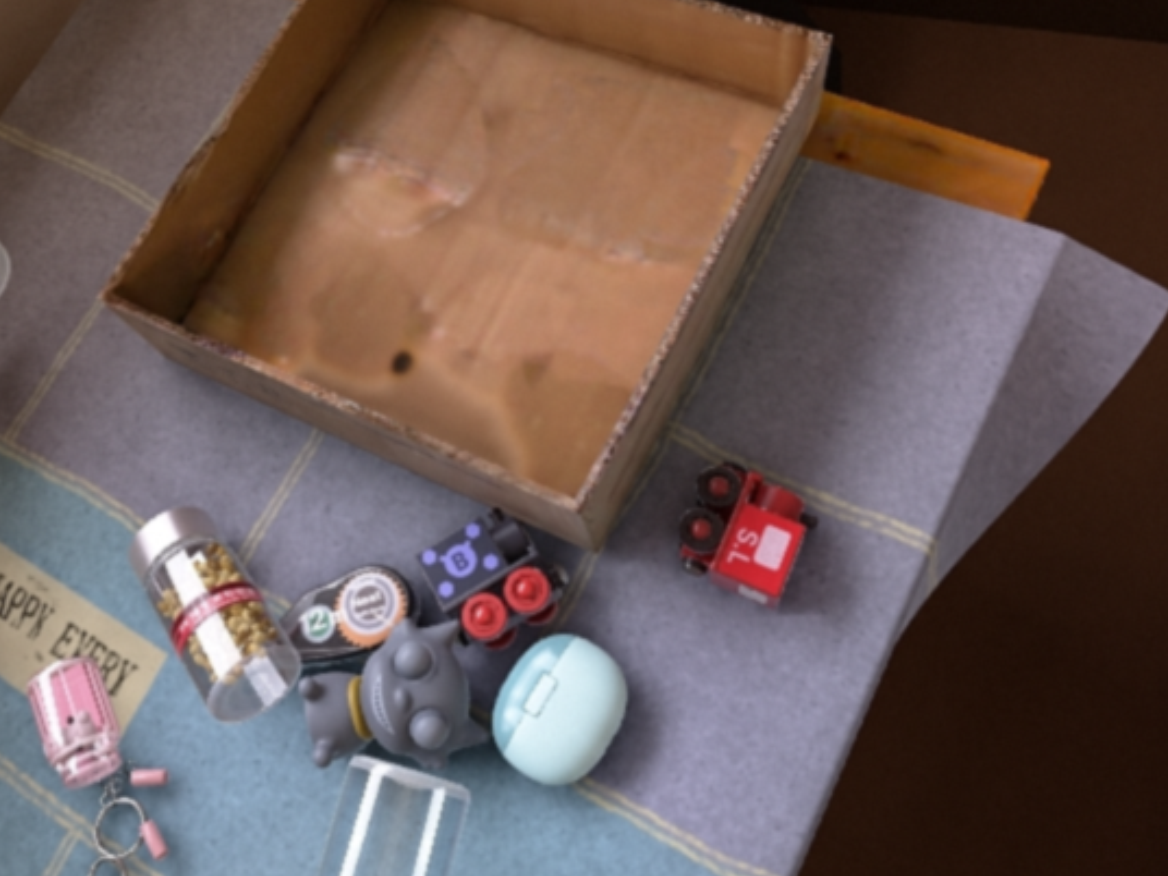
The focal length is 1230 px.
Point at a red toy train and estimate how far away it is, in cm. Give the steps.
Pixel: (737, 558)
Opposite edges: (693, 507), (794, 559)
Size in pixels = √((794 − 693)² + (559 − 507)²) = 114 px
Real size ≈ 4.5 cm
Distance from the camera = focal length × real size / size in pixels = 1230 × 4.5 / 114 = 48.6 cm
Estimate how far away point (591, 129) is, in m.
0.619
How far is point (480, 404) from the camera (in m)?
0.573
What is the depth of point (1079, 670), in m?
0.977
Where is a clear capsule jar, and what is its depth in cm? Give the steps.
Pixel: (236, 648)
Opposite edges: (178, 547), (268, 710)
Size in pixels = √((268 − 178)² + (710 − 547)²) = 186 px
Real size ≈ 8.0 cm
Distance from the camera = focal length × real size / size in pixels = 1230 × 8.0 / 186 = 52.9 cm
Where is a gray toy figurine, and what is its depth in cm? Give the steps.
Pixel: (430, 685)
Opposite edges: (307, 722), (468, 682)
Size in pixels = √((468 − 307)² + (722 − 682)²) = 166 px
Real size ≈ 6.8 cm
Distance from the camera = focal length × real size / size in pixels = 1230 × 6.8 / 166 = 50.4 cm
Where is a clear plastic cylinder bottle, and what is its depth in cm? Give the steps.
Pixel: (412, 829)
Opposite edges: (327, 839), (450, 875)
Size in pixels = √((450 − 327)² + (875 − 839)²) = 128 px
Real size ≈ 5.0 cm
Distance from the camera = focal length × real size / size in pixels = 1230 × 5.0 / 128 = 48.0 cm
